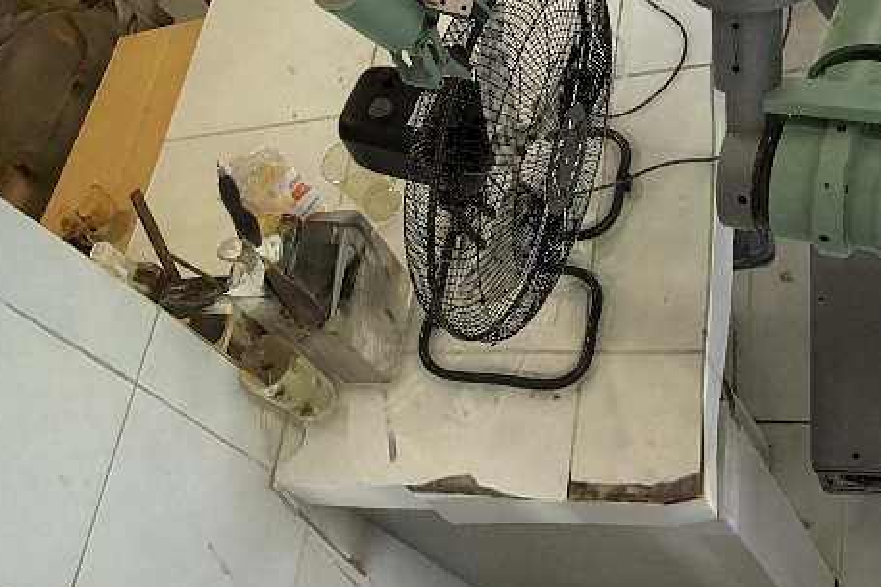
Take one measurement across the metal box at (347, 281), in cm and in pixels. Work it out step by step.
Physical size: about 21.5 cm
Opposite edges: (331, 373), (361, 212)
Size in pixels = sqrt((361 - 331)^2 + (373 - 212)^2) = 164 px
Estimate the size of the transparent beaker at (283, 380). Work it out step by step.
Physical size: about 13.9 cm
Opposite edges: (248, 345), (321, 418)
Size in pixels = sqrt((321 - 248)^2 + (418 - 345)^2) = 103 px
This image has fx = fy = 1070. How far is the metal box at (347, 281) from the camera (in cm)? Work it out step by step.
Depth = focal length * physical size / size in pixels = 1070 * 21.5 / 164 = 140.3 cm
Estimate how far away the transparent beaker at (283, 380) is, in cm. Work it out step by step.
Depth = focal length * physical size / size in pixels = 1070 * 13.9 / 103 = 144.4 cm
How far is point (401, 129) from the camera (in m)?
1.125
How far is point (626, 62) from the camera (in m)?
1.453
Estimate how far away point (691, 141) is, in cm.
133.9
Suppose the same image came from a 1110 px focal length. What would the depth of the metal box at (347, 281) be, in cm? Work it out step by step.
Depth = focal length * physical size / size in pixels = 1110 * 21.5 / 164 = 145.5 cm
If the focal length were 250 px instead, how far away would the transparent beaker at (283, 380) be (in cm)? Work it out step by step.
Depth = focal length * physical size / size in pixels = 250 * 13.9 / 103 = 33.7 cm
